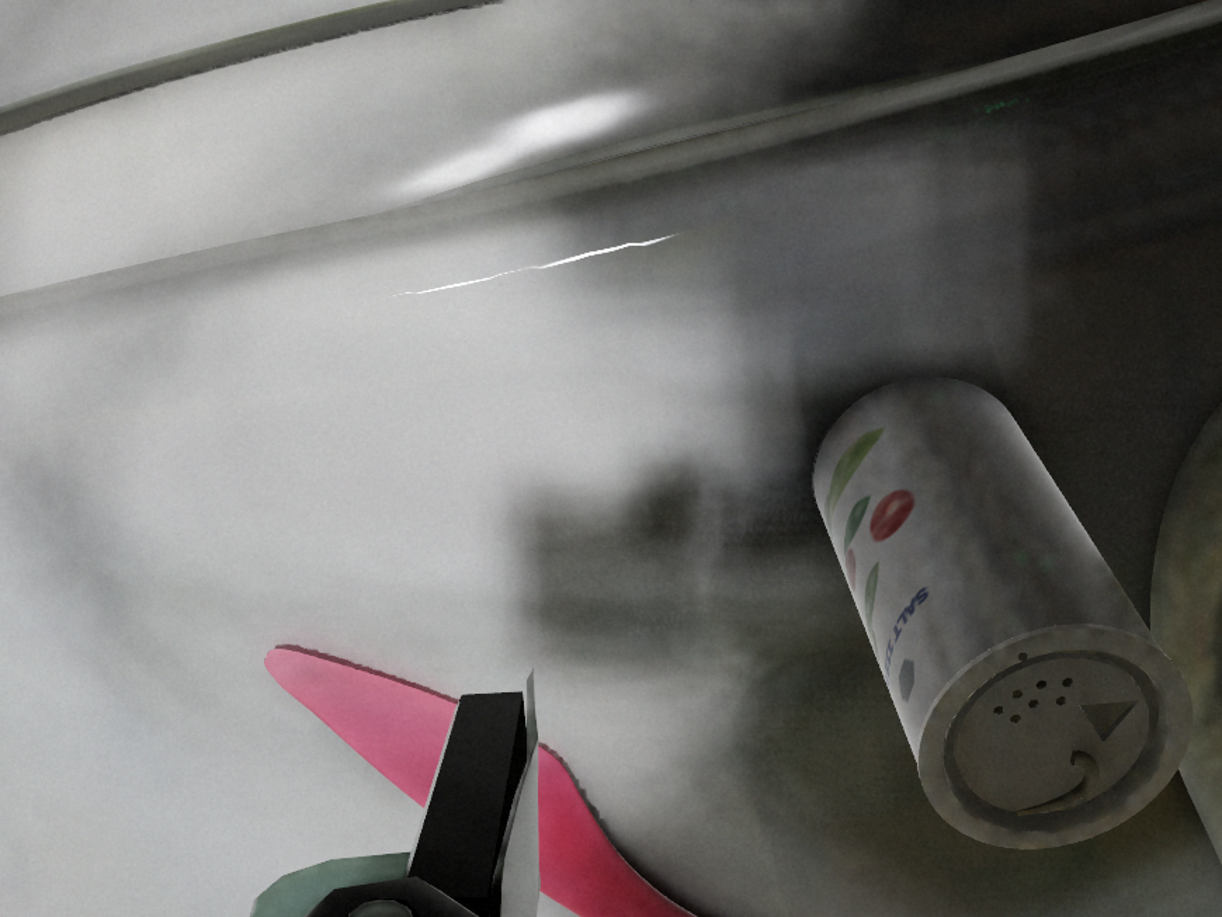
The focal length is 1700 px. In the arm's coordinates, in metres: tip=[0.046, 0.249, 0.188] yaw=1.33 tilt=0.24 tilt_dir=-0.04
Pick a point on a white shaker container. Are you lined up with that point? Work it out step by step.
White shaker container: at (996, 528)
Where the gripper would land: (784, 176)
Error right in the picture ~ 0.027 m
Error up in the picture ~ -0.036 m
Picture right, in the arm's axes = (cos(yaw), sin(yaw)) = (cos(1.33), sin(1.33)) = (0.238, 0.971)
Picture up, in the arm's axes = (-sin(yaw), cos(yaw)) = (-0.971, 0.238)
Move = error right * picture right + error up * picture up = 0.027 * (0.238, 0.971) + (-0.036) * (-0.971, 0.238) = (0.041, 0.018) m
Goal = tip + move = (0.046, 0.249) + (0.041, 0.018) = (0.087, 0.267) m
Distance to move = sqrt(0.041**2 + 0.018**2) = 0.045 m
Lined up (within 0.02 m)? 0.045 >= 0.02, so no
